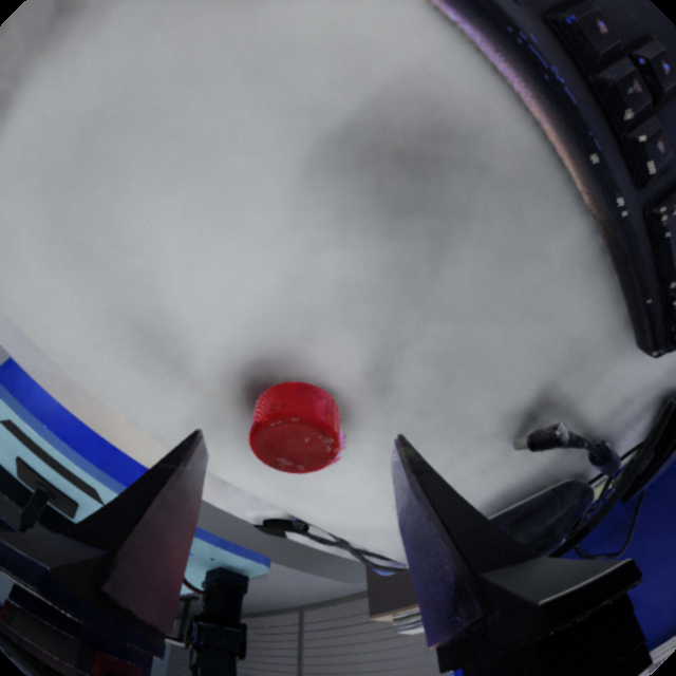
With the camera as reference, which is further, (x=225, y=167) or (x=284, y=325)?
(x=284, y=325)

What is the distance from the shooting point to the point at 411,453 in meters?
0.091

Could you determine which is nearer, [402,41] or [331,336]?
[402,41]

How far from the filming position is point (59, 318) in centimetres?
9.2

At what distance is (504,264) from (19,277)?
0.604ft

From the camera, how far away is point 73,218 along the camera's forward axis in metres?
0.075

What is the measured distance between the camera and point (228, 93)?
0.063 m

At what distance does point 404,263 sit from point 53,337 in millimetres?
142

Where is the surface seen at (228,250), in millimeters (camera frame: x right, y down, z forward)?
(-31, -25, 85)

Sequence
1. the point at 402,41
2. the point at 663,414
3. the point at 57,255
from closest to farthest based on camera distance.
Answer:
the point at 402,41 → the point at 57,255 → the point at 663,414

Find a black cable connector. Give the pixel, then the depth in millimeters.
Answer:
(544, 440), 109 millimeters

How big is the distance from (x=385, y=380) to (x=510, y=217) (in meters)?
0.068

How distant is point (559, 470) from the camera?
14.9 cm

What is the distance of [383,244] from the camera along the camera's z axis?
0.085m

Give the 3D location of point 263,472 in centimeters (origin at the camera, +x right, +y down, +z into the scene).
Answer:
(-3.4, 6.1, 13.3)

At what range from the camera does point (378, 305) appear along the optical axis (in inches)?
3.72

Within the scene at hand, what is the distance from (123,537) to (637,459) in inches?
8.91

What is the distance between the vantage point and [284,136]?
0.230ft
